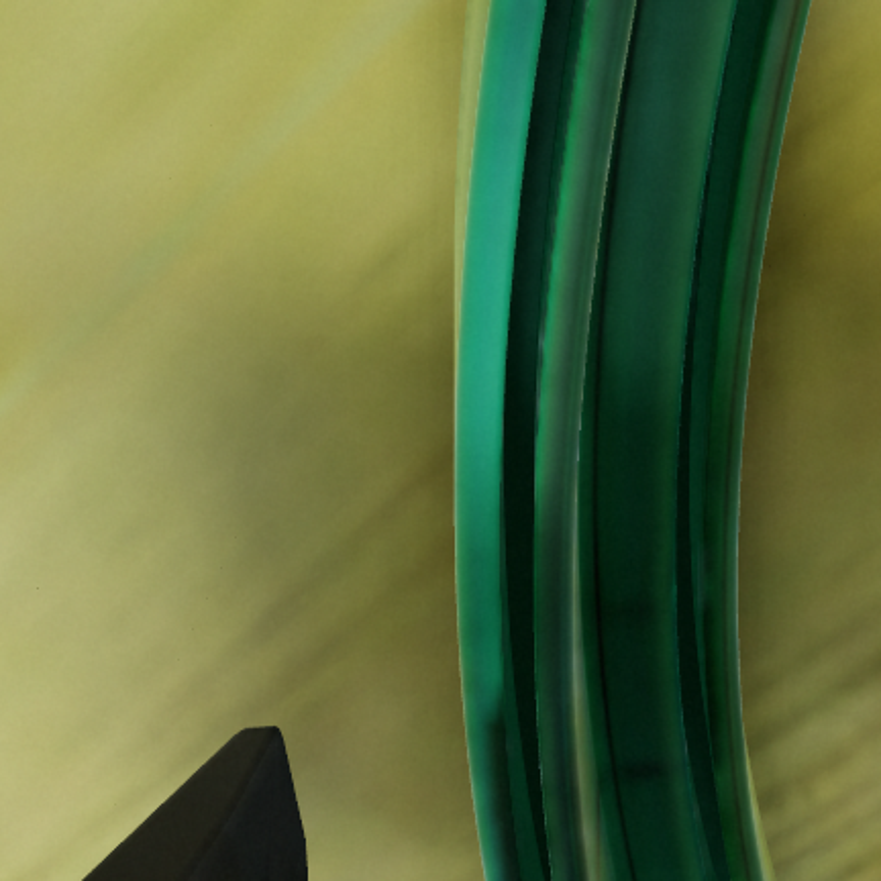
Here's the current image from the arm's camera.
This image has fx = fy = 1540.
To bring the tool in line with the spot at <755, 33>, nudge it right.
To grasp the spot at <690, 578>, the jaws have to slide right.
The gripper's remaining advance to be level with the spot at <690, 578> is 1.4 inches.
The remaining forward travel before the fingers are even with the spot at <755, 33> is 1.0 inches.
